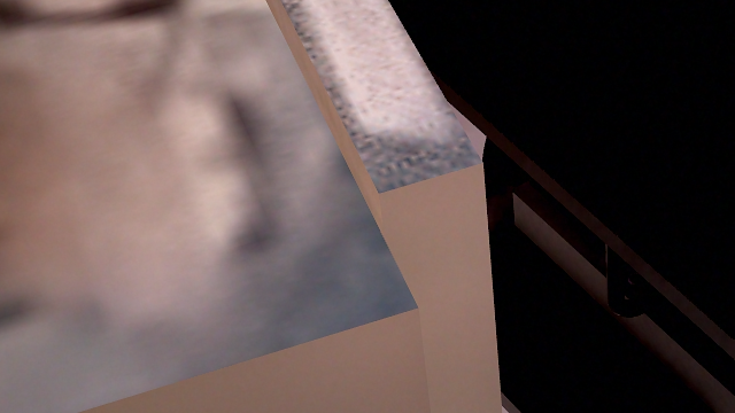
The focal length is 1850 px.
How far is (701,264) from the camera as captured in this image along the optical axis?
668mm

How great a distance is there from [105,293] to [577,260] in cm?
54.9

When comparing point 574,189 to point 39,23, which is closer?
point 39,23

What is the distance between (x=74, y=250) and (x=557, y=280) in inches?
21.77

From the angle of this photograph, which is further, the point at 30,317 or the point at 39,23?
the point at 39,23

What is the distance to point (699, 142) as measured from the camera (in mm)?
716

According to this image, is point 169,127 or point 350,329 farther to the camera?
point 169,127

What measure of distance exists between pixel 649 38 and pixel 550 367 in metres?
0.177

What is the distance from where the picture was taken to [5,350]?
1.165 ft

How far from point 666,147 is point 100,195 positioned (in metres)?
0.373

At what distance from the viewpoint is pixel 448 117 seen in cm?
37.7

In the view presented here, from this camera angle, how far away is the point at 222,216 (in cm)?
37.7

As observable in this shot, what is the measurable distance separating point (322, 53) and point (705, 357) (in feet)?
1.550

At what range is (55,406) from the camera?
34.3 cm

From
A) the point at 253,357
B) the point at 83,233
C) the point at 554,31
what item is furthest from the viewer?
the point at 554,31

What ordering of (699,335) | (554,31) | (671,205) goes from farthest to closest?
(699,335)
(554,31)
(671,205)

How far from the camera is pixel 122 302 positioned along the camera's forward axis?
1.186 ft

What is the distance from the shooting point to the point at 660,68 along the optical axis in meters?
0.751

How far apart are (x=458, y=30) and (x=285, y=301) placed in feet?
1.440

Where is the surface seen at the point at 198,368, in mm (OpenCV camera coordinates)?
(-32, 30, 346)

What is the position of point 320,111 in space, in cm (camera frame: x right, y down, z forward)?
(-1.0, -2.0, 39.8)

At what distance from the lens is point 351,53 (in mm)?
395

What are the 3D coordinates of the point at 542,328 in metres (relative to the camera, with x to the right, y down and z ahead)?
(0.083, 0.058, 0.882)
